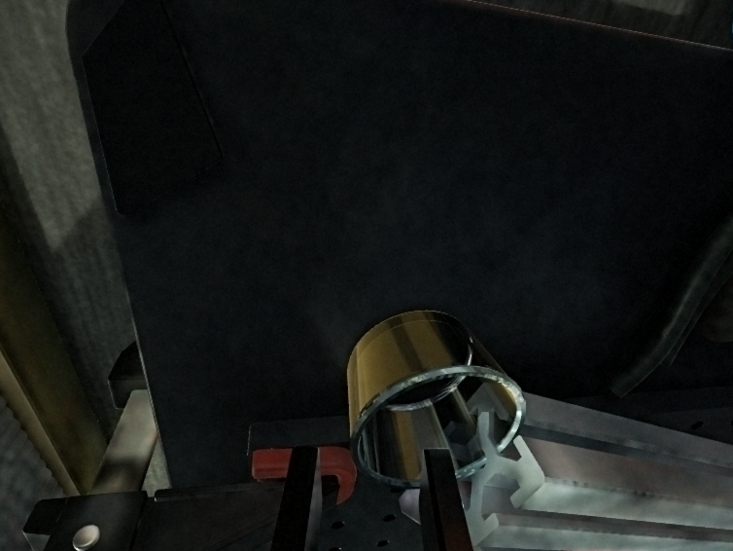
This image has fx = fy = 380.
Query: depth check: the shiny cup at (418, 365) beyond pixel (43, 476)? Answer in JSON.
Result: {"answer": false}
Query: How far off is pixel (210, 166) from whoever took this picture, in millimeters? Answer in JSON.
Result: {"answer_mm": 98}
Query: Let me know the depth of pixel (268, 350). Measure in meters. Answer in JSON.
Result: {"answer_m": 0.133}
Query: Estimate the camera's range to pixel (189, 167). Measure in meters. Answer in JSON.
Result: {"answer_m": 0.094}
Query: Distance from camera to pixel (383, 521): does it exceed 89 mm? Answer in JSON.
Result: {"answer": true}
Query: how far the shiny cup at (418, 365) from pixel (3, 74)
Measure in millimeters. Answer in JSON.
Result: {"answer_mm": 962}
